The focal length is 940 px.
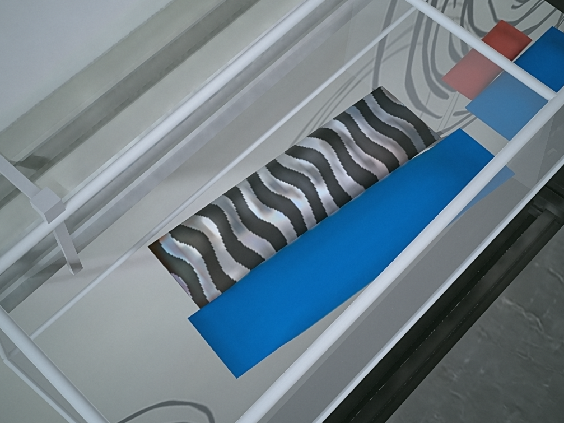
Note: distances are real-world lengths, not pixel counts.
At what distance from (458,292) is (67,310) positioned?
0.481m

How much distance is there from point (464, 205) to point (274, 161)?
7.8cm

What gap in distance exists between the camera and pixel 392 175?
300mm

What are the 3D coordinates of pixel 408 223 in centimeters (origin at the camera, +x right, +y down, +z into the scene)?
(3.9, 0.4, 28.8)

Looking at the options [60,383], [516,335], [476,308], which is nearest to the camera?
[60,383]

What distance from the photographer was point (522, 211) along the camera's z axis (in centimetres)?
76.6

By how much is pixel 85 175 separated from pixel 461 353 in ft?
1.462

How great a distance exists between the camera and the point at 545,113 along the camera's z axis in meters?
0.269

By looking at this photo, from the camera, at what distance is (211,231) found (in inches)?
11.70

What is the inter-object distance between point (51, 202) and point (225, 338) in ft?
0.222

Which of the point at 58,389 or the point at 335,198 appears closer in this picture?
the point at 58,389

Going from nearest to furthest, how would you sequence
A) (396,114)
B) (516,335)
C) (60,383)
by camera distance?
(60,383) → (396,114) → (516,335)

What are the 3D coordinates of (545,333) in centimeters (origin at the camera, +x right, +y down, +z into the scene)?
(18.5, 8.5, 65.7)

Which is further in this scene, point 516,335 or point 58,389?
point 516,335

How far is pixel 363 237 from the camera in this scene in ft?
0.934

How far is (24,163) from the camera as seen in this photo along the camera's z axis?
26.5cm

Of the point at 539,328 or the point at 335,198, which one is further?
the point at 539,328

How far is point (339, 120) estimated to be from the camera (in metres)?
0.318

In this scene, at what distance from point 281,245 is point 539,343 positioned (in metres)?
0.409

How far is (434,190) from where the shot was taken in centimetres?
29.3

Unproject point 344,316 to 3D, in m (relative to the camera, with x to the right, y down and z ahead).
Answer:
(0.016, 0.027, 0.238)

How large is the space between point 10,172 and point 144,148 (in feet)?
0.121

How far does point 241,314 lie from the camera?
0.918 ft
